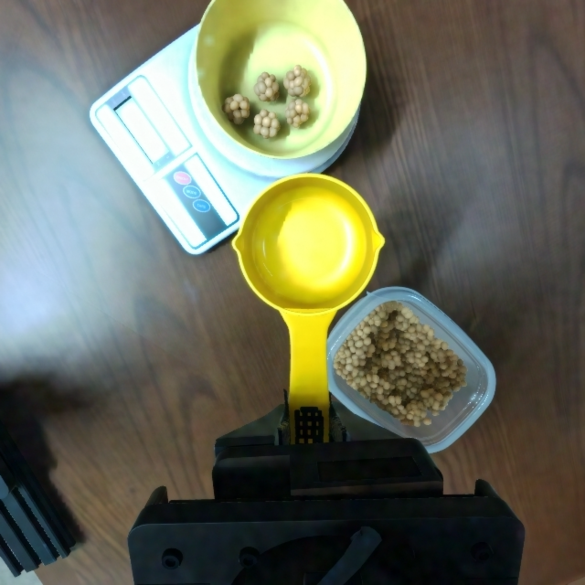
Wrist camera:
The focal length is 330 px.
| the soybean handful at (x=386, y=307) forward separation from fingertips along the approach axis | 119 mm. |
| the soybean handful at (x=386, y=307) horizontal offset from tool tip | 75 mm right. |
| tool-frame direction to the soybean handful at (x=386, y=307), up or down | Up. |
